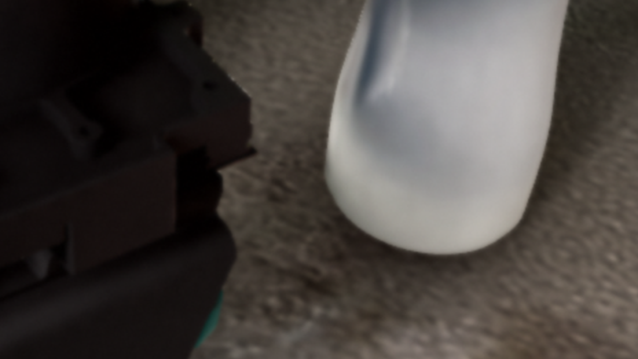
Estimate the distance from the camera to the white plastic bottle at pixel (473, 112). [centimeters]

I'd say 41.4 cm.

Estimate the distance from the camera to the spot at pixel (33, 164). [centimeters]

I'd say 22.6 cm.

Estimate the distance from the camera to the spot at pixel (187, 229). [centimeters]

I'd say 26.6 cm.

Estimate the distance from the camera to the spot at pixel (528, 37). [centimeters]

I'd say 40.6 cm.

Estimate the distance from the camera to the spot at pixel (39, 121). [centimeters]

I'd say 23.4 cm.

